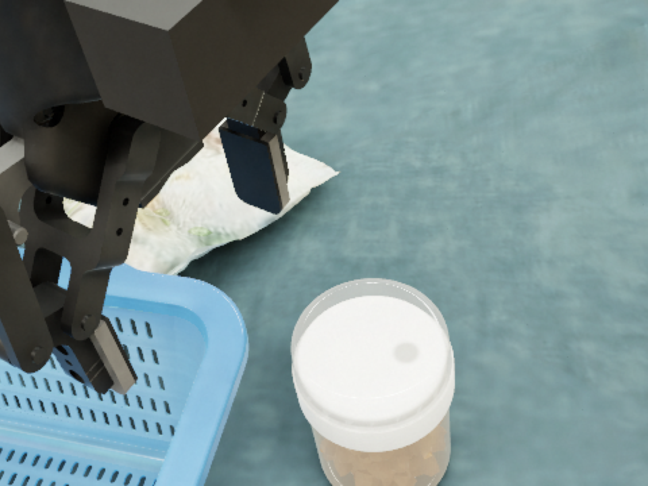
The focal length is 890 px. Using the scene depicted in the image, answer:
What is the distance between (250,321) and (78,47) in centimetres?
31.1

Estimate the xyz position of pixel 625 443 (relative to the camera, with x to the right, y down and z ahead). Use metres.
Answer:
(0.142, 0.095, 0.425)

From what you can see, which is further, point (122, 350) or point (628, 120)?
point (628, 120)

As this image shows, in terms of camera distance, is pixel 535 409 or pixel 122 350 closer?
pixel 122 350

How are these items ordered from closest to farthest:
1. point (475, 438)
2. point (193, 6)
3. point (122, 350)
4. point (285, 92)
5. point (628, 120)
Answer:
point (193, 6) < point (122, 350) < point (285, 92) < point (475, 438) < point (628, 120)

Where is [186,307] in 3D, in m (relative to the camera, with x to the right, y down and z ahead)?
(-0.058, 0.027, 0.376)

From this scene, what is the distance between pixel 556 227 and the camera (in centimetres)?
51.8

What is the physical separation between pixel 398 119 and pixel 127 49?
0.45 meters

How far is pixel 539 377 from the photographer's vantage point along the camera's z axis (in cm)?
45.4

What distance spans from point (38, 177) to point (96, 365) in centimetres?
7.5

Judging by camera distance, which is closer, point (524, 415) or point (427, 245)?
point (524, 415)

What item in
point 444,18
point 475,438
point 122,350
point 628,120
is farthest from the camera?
point 444,18

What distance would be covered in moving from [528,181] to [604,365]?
136mm

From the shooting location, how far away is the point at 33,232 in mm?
259

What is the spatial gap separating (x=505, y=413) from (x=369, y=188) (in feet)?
0.58

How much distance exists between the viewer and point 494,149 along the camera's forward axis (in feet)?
1.86

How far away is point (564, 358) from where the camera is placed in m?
0.46

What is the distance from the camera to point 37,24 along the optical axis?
196 mm

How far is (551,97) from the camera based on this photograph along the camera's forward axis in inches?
23.36

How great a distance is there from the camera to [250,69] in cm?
17.1

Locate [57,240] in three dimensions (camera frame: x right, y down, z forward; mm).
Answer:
(-77, -1, 254)

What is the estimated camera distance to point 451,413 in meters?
0.45

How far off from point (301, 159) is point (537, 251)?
0.16 metres
